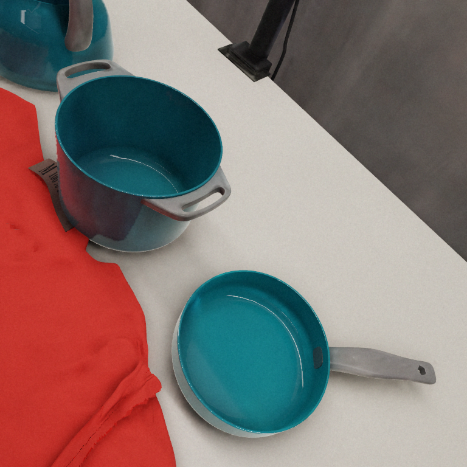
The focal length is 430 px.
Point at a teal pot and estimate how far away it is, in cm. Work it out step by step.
Location: (120, 119)
Opposite edges: (137, 76), (148, 251)
Apparent size = √((148 − 137)² + (251 − 76)²) = 175 px
Physical size ≈ 13.2 cm
Depth = focal length × physical size / apparent size = 430 × 13.2 / 175 = 32.4 cm
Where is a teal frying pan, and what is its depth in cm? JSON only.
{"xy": [254, 343], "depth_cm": 32.4}
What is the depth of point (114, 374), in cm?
27.2
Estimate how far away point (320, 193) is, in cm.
44.4
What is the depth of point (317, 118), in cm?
62.6
